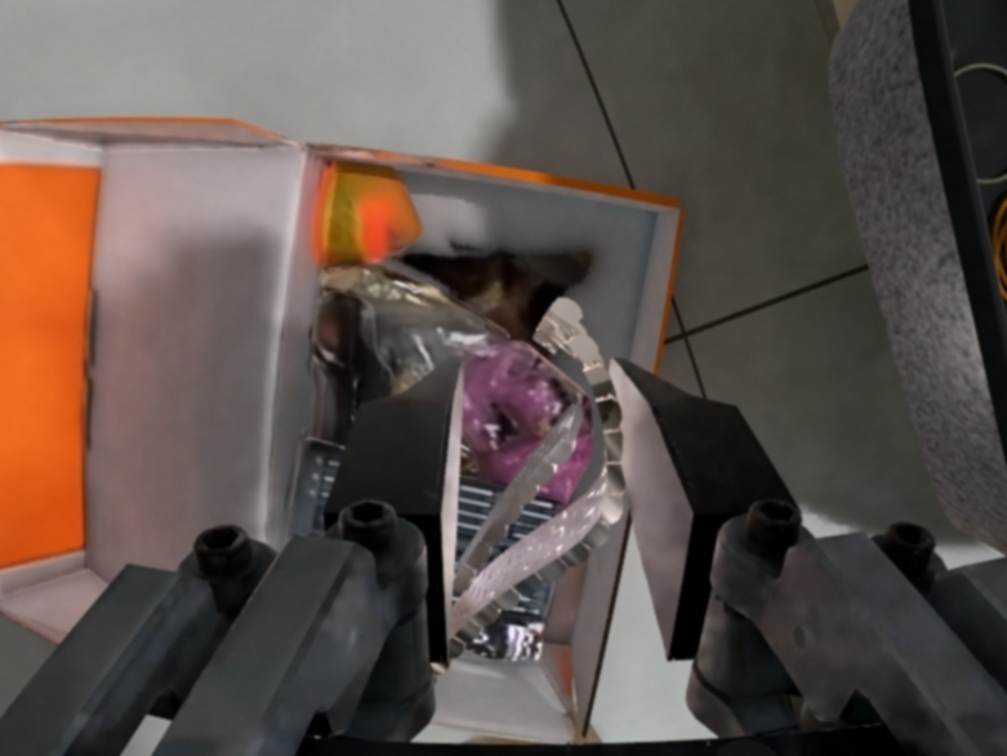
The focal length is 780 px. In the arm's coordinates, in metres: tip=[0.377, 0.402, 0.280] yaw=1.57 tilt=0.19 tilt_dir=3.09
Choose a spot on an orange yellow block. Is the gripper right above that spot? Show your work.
Orange yellow block: pixel (375, 199)
Where the gripper would land: (501, 260)
Error right in the picture ≈ -0.063 m
Error up in the picture ≈ 0.035 m
Picture right, in the arm's axes = (cos(yaw), sin(yaw)) = (cos(1.57), sin(1.57)) = (0.001, 1.000)
Picture up, in the arm's axes = (-sin(yaw), cos(yaw)) = (-1.000, 0.001)
Move = error right * picture right + error up * picture up = -0.063 * (0.001, 1.000) + 0.035 * (-1.000, 0.001) = (-0.035, -0.063) m
Target = tip + move = (0.377, 0.402) + (-0.035, -0.063) = (0.342, 0.339) m
Distance to move = sqrt((-0.035)^2 + (-0.063)^2) = 0.072 m
Lined up (within 0.02 m)? 0.072 >= 0.02, so no
